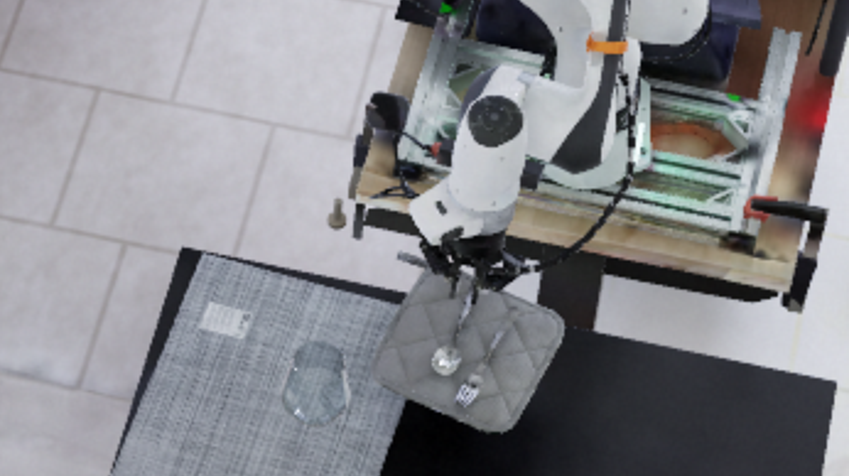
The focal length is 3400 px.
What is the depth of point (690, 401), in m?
4.506
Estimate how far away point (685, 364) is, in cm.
454.1
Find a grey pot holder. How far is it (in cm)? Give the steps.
Pixel: (401, 349)
Opposite edges: (392, 316), (539, 379)
Apparent size = sqrt((539 - 392)^2 + (379 - 316)^2) = 160 px
True size: about 20.9 cm
Distance from the camera = focal length * true size / apparent size = 3400 * 20.9 / 160 = 444.1 cm
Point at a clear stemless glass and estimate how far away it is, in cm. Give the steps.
Pixel: (327, 388)
Opposite edges: (315, 341), (315, 426)
Apparent size = 426 - 341 = 85 px
True size: about 11.2 cm
Distance from the camera = focal length * true size / apparent size = 3400 * 11.2 / 85 = 448.0 cm
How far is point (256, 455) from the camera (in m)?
4.439
